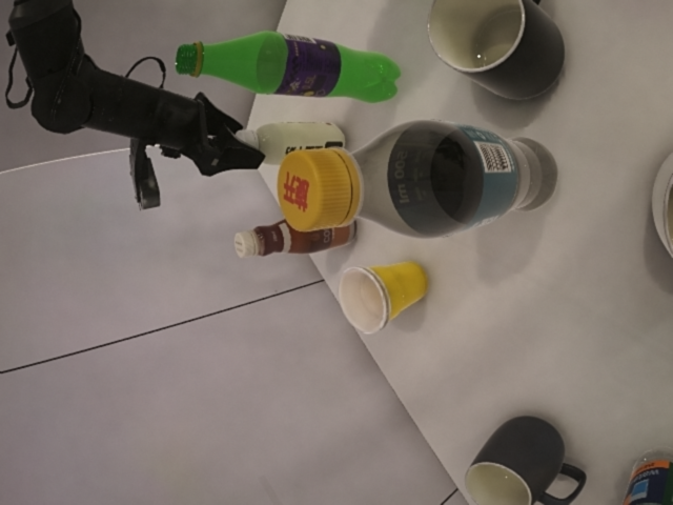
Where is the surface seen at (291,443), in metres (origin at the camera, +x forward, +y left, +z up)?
(0.378, 0.056, -0.240)

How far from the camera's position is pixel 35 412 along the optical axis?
26.1 centimetres

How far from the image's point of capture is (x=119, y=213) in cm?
48.2

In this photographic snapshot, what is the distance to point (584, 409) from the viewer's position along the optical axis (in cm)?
24.8

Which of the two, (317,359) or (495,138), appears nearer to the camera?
(495,138)

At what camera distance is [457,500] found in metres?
0.387

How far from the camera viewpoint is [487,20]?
0.242 meters

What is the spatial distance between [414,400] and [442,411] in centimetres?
4.9

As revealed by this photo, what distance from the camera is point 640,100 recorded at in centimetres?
16.8

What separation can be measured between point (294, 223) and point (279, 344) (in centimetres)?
36.9

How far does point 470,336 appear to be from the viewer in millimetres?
353

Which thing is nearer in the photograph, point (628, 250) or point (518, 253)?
point (628, 250)

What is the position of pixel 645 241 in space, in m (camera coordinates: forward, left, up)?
(0.191, -0.247, 0.009)

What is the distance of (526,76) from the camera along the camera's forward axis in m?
0.201

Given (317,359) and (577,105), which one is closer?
(577,105)

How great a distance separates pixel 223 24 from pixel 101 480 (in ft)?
2.358

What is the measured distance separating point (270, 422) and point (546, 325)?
1.106ft
